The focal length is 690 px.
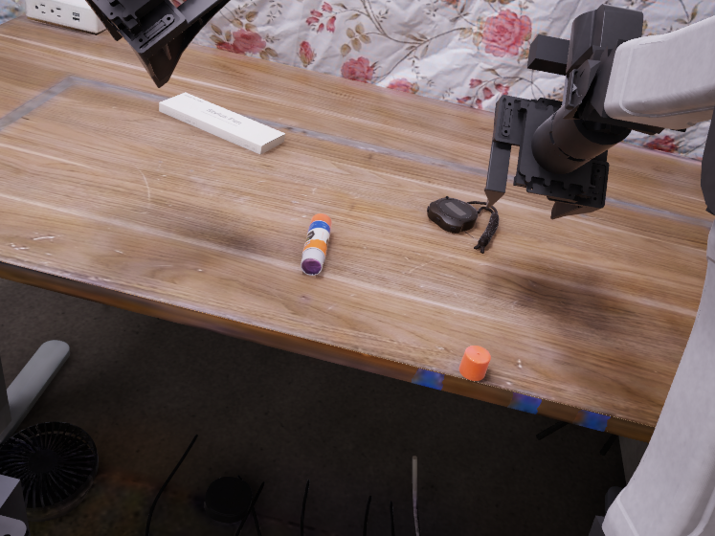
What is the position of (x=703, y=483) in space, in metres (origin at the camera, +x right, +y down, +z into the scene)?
(0.171, 0.107, 0.342)

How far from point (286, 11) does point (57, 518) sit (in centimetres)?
110.9

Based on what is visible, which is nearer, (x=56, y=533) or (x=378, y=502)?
(x=56, y=533)

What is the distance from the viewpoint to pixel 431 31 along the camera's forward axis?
1.242m

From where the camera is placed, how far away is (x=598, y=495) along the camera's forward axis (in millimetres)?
1716

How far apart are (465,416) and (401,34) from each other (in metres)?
1.041

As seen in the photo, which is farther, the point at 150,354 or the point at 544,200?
the point at 150,354

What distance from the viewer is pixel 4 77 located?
106.9 centimetres

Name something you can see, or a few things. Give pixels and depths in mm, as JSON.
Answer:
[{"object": "floor fan", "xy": [51, 474], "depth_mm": 1412}, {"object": "white flat long box", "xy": [212, 122], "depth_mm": 1029}]

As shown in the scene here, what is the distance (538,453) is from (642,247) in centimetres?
96.7

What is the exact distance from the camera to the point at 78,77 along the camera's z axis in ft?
3.659

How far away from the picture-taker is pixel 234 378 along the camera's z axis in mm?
1826

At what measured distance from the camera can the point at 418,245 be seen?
2.890 ft

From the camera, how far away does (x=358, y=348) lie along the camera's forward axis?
2.310 ft

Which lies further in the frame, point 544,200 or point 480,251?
point 544,200

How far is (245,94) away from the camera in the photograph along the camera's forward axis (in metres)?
1.172

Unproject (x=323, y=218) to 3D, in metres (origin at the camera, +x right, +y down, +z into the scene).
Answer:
(-0.041, -0.060, 0.843)

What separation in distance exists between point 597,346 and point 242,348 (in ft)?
4.251
